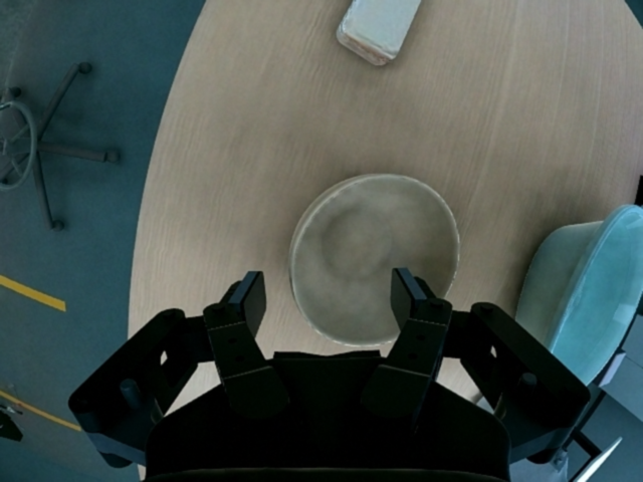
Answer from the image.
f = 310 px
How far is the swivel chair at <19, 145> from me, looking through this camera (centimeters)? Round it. roughly 52 cm
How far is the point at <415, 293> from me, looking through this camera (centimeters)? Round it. roughly 12 cm
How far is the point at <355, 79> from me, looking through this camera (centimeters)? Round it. roughly 18 cm
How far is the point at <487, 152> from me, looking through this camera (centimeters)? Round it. roughly 21 cm
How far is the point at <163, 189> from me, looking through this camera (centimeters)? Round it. roughly 17 cm
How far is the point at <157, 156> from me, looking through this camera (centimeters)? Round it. roughly 17 cm
